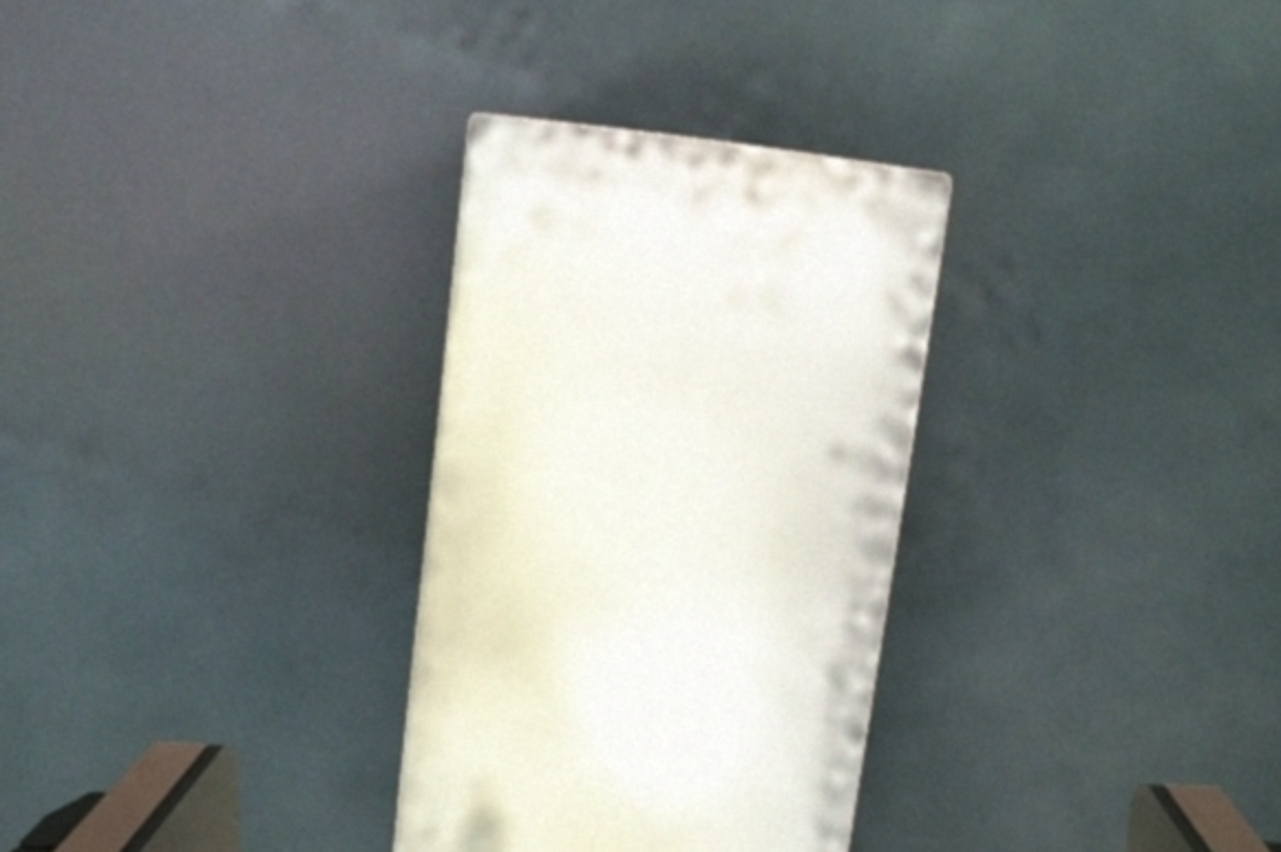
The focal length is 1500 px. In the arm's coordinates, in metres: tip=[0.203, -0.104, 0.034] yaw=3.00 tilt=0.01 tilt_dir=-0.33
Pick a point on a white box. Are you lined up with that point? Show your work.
White box: pixel (707, 380)
Spot straight below the gripper: (688, 678)
Gap right in the image ~ 0.001 m
Gap up in the image ~ 0.038 m
Image right, in the arm's axes = (cos(yaw), sin(yaw)) = (cos(3.00), sin(3.00)) = (-0.990, 0.141)
Image up, in the arm's axes = (-sin(yaw), cos(yaw)) = (-0.141, -0.990)
Move = gap right * image right + gap up * image up = 0.001 * (-0.990, 0.141) + 0.038 * (-0.141, -0.990) = (-0.006, -0.037) m
New position = tip + move = (0.203, -0.104) + (-0.006, -0.037) = (0.197, -0.141) m
Length of the move = sqrt((-0.006)**2 + (-0.037)**2) = 0.037 m
Lined up (within 0.02 m)? 0.037 >= 0.02, so no
